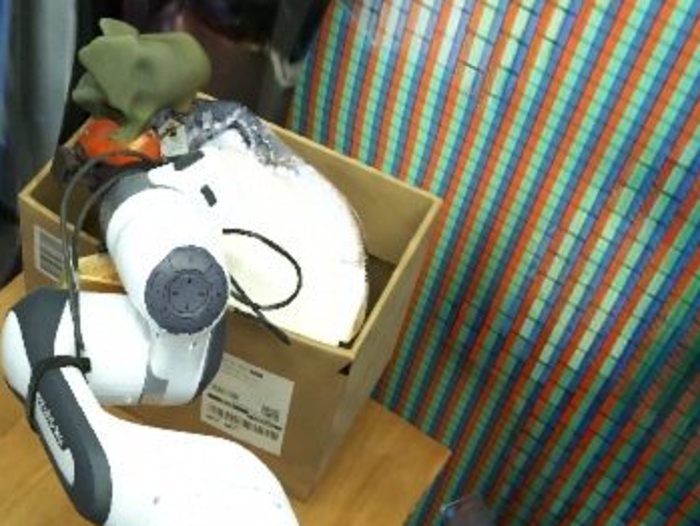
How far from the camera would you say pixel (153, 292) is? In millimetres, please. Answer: The depth is 915 millimetres.
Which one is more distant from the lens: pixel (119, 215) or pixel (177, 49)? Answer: Pixel (177, 49).
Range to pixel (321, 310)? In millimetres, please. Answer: It's 1233 millimetres away.
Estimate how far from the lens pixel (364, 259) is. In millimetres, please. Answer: Somewhere near 1285 millimetres.
